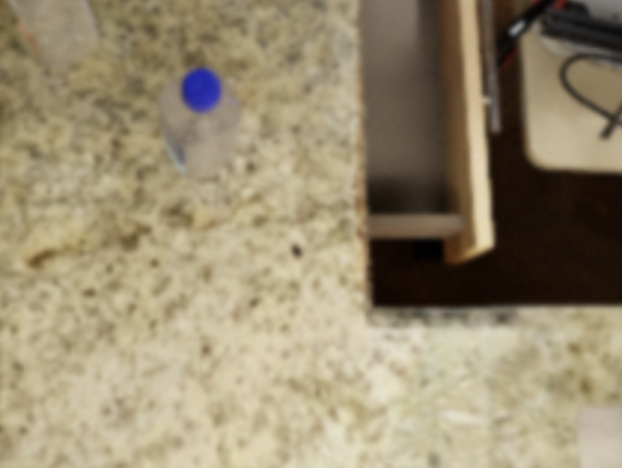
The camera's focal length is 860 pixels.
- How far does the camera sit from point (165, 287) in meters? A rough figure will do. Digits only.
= 0.81
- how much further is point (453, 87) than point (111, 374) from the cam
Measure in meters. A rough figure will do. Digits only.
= 0.18
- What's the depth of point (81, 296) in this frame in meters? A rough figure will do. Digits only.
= 0.80
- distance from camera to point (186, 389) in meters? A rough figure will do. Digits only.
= 0.80
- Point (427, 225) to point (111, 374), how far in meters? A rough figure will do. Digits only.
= 0.36
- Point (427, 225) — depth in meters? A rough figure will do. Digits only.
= 0.92
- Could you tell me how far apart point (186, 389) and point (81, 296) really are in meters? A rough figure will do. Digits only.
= 0.13
